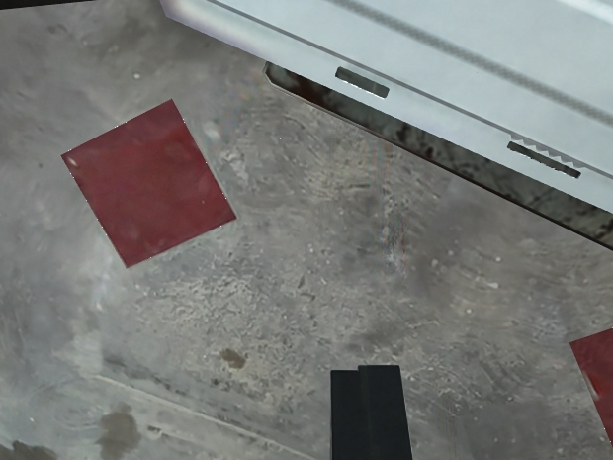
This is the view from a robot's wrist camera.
### How far is point (76, 165) from where the picture was taken? Reply in plain English.
4.6 ft or so.

### Checking: how far is point (531, 371) from point (453, 364)? Reply in plain English.
approx 0.5 ft

### Where along the depth axis is point (375, 415), counting from the camera? Reply in plain English.
The camera is 0.4 ft from point (375, 415).

### In three-dimensional space, how far apart are point (76, 165) and point (481, 63)? Reply in plain English.
They're about 4.3 ft apart.

### Where along the depth axis is point (306, 47), counting from the camera? Reply in plain English.
It's about 0.6 ft away.

### How far does point (453, 364) lie from the point of view of this shot? Reply in plain English.
It's roughly 4.7 ft from the lens.

### Which is more close to camera, point (481, 63) or point (118, 343)? Reply in plain English.
Point (481, 63).

### From this vantage point, how far off is point (531, 371)? Reply in plain English.
The camera is 4.6 ft from point (531, 371).

